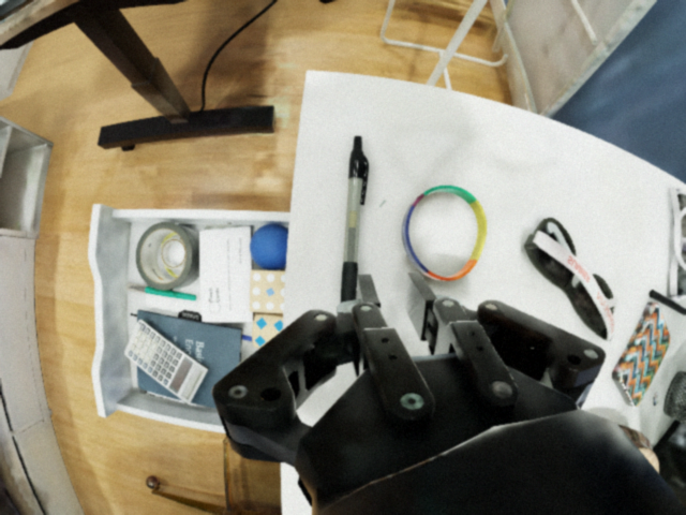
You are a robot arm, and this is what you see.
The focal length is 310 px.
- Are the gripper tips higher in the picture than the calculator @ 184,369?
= yes
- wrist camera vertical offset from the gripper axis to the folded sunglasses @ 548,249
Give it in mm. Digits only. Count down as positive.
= -12
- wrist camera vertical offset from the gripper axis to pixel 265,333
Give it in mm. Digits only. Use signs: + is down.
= 153
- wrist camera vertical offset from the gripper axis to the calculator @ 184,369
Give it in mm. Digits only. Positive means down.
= 216
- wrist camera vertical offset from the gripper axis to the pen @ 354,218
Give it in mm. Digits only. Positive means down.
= -29
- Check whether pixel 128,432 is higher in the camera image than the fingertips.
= no
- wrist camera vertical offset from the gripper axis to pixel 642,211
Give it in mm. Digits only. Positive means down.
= -42
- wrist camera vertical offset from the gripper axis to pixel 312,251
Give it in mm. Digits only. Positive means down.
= -7
